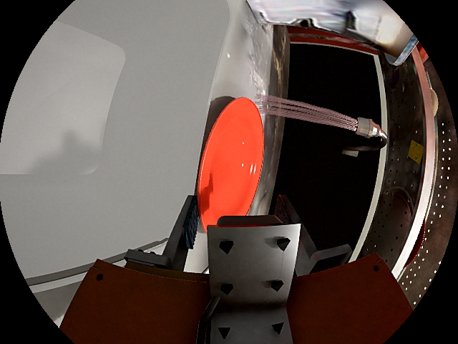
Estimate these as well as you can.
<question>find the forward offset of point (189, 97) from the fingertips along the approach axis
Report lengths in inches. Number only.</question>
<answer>2.3</answer>
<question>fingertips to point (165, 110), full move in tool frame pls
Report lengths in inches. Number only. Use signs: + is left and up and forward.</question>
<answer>[3.3, 3.3, 2.8]</answer>
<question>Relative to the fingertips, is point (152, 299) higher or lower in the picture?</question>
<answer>lower</answer>
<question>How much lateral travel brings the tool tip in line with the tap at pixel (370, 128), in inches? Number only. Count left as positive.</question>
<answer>-9.6</answer>
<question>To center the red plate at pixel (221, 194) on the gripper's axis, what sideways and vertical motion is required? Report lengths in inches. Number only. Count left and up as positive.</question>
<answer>[0.7, -0.9]</answer>
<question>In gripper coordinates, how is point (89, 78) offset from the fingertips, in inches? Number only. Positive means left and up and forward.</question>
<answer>[9.9, 6.6, 4.1]</answer>
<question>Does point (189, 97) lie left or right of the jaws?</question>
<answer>left</answer>
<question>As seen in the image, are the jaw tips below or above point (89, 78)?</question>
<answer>below</answer>
